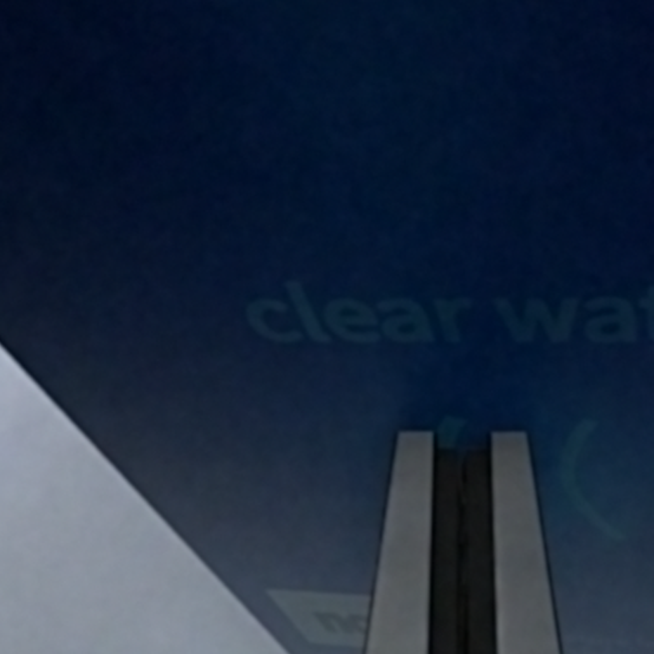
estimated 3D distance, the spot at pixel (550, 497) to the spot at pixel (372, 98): 5.9 cm
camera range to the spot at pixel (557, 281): 7.9 cm
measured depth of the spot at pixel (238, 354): 9.6 cm
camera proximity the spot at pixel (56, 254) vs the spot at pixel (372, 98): the spot at pixel (372, 98)
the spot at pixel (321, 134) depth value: 7.0 cm
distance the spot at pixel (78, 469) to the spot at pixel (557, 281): 20.1 cm
